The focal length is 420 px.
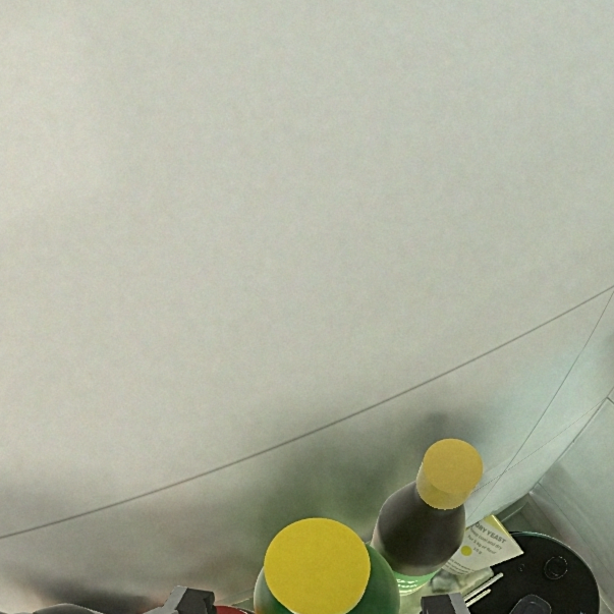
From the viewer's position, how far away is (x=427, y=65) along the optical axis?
91mm

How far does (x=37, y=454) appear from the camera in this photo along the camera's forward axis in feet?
0.386

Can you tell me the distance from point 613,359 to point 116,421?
0.468 metres

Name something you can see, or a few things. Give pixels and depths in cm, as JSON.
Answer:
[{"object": "green bottle", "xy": [304, 570], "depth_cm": 12.4}, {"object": "soy sauce bottle", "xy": [419, 551], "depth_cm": 19.7}]

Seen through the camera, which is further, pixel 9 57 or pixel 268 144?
pixel 268 144

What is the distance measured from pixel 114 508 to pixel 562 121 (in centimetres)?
23.7

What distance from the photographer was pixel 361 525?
0.311 meters

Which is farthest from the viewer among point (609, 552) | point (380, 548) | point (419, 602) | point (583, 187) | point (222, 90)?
point (609, 552)

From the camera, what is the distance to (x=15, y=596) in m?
0.177

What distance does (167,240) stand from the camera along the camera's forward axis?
3.75 inches

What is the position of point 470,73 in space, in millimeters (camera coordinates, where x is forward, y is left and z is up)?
(96, -44, 65)

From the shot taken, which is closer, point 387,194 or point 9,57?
point 9,57

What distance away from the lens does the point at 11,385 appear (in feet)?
0.322

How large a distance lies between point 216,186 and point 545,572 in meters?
0.665

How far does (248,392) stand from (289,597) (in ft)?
0.241

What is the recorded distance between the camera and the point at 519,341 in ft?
0.697

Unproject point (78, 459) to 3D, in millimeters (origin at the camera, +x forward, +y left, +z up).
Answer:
(128, 83, -54)

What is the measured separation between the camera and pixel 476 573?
29.8 cm
